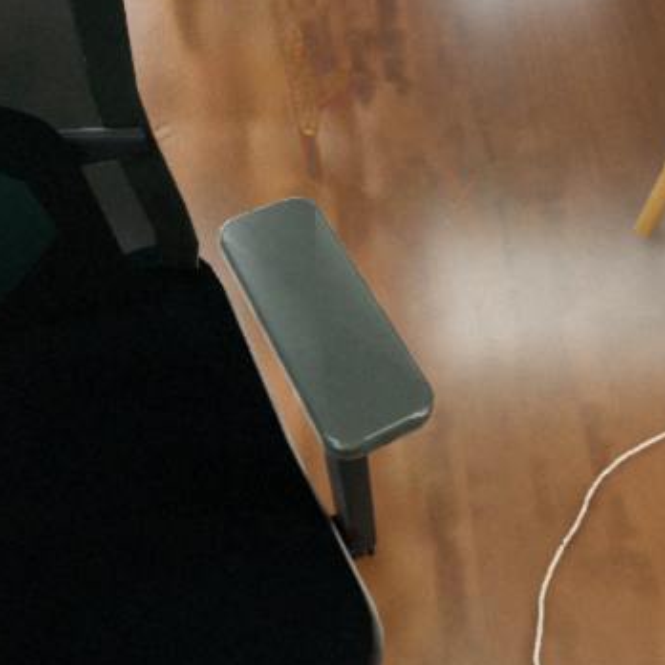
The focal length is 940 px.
1. Say how far the point at (249, 241) is from the point at (318, 192). Use feet. Just the number.
4.0
2. Say the depth of the point at (226, 572). Use feet. Just the number.
2.9
3. Would the point at (576, 589) be farther from the viewpoint than the point at (583, 321)? Yes or no?
no
4. Find the distance between the point at (249, 241) and the camera. Use feet. Just the number.
2.4
5. Measure how far the point at (385, 392) and the point at (205, 195) are from each other. Use feet. Just the number.
4.6
6. Please tell me the depth of the point at (318, 192) as seen from the camera. Use feet. Just the number.
6.4
